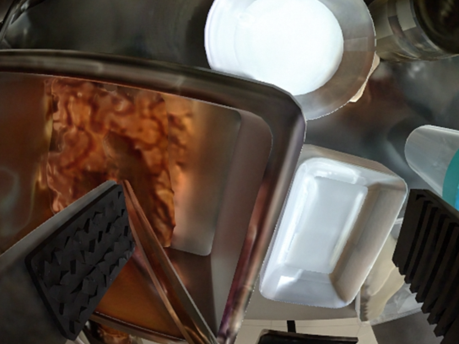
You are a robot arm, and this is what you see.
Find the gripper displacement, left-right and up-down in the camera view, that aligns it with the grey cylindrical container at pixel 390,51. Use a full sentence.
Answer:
In the plane normal to the approach direction, the tool must move to align with the grey cylindrical container at pixel 390,51 by 0.123 metres to the right and 0.082 metres up.
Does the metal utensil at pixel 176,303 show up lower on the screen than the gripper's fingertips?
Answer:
Yes.
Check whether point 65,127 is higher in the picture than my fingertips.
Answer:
Yes.
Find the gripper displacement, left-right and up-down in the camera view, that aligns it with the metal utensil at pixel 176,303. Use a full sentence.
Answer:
In the plane normal to the approach direction, the tool must move to align with the metal utensil at pixel 176,303 by 0.085 metres to the left and 0.152 metres down.
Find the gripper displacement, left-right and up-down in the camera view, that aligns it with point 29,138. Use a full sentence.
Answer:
In the plane normal to the approach direction, the tool must move to align with point 29,138 by 0.292 metres to the left and 0.003 metres up.
